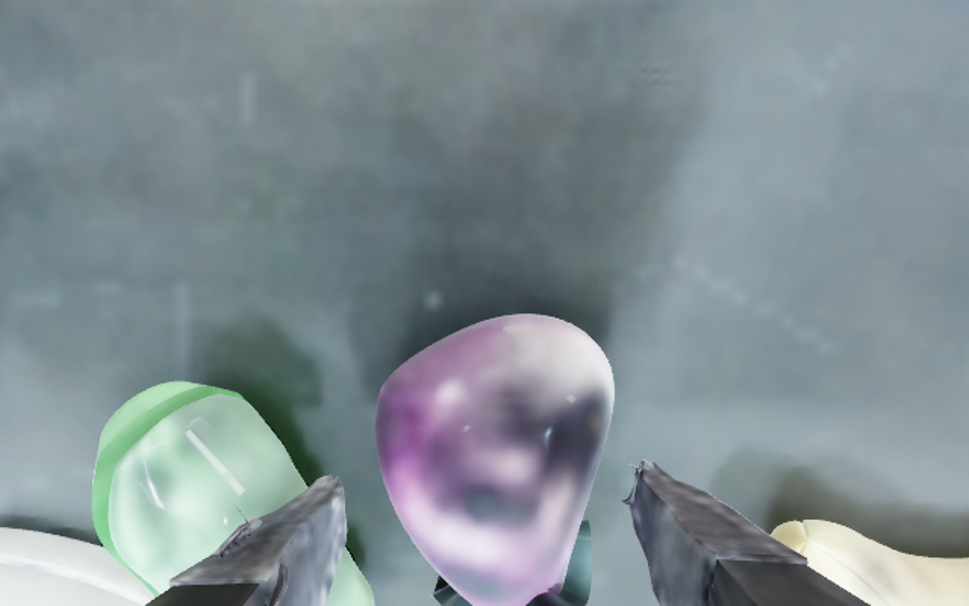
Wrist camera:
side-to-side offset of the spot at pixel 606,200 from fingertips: right by 21mm
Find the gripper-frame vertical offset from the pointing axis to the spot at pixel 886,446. down by 11mm
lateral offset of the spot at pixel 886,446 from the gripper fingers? right by 92mm
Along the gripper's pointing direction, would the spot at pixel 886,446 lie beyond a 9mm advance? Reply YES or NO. YES
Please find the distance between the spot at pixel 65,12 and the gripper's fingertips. 102mm
